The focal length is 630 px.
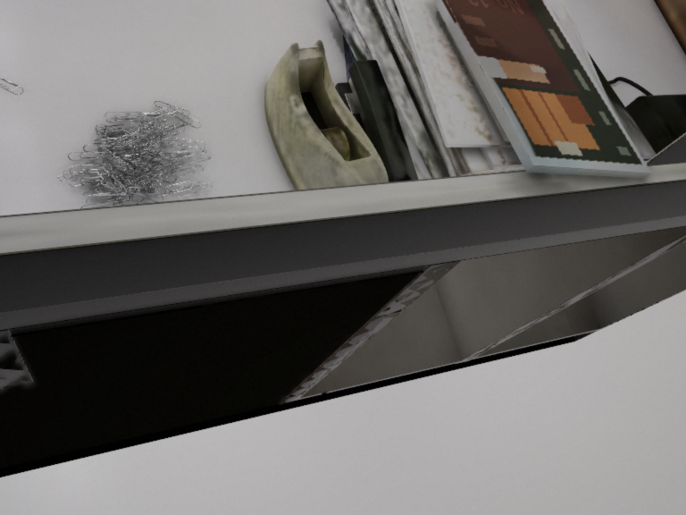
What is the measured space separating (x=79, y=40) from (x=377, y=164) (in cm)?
29.9

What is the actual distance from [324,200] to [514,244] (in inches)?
10.81

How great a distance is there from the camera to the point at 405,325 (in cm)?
140.2

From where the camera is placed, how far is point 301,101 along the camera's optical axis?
0.577m

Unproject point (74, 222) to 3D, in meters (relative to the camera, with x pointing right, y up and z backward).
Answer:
(-0.173, 0.023, -0.411)

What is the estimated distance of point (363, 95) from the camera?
596 mm

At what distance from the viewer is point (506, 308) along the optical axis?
122.8 centimetres

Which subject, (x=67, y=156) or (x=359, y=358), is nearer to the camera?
(x=67, y=156)

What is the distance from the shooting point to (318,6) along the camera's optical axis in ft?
2.290

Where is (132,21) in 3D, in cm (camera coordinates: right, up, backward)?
(-20.3, 22.8, -61.2)

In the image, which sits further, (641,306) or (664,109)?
(641,306)

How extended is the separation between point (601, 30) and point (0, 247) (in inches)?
30.93

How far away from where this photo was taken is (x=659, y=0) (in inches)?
35.80

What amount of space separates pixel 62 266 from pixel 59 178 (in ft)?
0.432

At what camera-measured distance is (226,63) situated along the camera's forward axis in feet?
2.056

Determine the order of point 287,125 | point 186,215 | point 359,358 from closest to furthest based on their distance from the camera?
point 186,215
point 287,125
point 359,358

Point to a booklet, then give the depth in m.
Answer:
(566, 97), 0.595 m

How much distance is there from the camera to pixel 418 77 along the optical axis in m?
0.605
